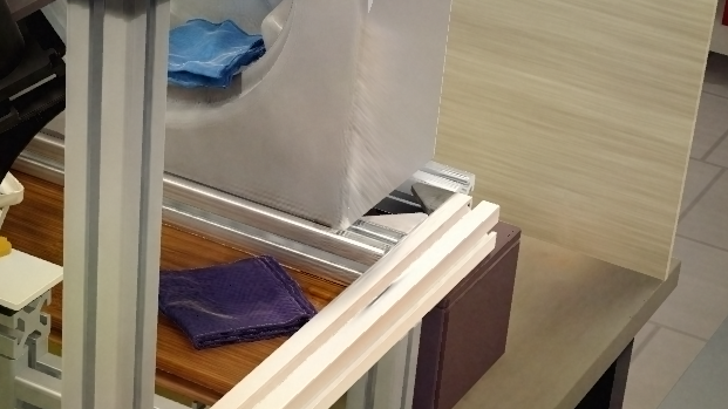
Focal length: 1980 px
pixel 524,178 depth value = 1.84 m
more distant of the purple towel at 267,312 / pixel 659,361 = pixel 659,361
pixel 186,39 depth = 1.58 m
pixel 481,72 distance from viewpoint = 1.82 m
